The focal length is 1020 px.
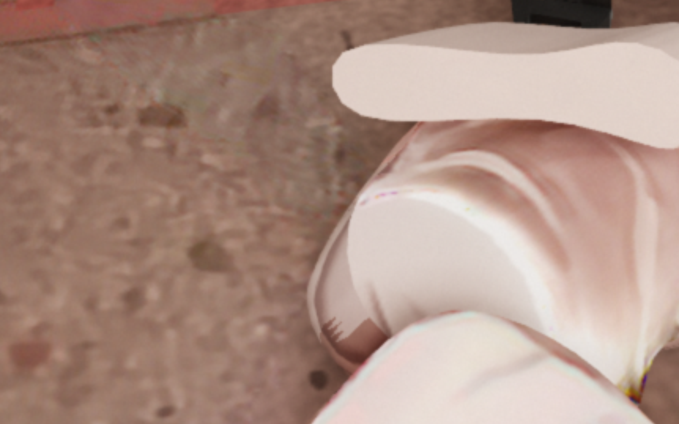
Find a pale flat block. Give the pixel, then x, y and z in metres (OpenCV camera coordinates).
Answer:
(569, 65), at (0.103, -0.066, 0.448)

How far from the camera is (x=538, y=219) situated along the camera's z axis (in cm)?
48.3

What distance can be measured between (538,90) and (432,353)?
12.9 cm

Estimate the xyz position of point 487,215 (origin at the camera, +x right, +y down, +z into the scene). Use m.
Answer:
(0.072, 0.002, 0.492)

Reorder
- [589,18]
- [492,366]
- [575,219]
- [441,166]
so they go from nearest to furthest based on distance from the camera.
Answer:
[492,366] → [575,219] → [441,166] → [589,18]

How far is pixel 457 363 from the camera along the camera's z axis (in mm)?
439

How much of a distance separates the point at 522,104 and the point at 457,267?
0.086 m

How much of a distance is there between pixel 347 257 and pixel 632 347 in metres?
0.150

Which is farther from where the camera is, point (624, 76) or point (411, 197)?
point (411, 197)

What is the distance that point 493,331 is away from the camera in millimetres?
440

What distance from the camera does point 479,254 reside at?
0.492 meters

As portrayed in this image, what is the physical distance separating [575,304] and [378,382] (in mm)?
107

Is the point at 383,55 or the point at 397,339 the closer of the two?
the point at 397,339

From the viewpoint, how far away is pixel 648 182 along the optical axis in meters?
0.481

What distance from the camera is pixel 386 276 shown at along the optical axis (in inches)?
19.79

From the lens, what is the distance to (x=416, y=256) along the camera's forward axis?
1.643 ft

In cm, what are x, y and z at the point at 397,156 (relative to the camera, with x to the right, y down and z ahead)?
(3.1, -2.9, 52.9)

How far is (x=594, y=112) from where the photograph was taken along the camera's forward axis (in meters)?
0.451
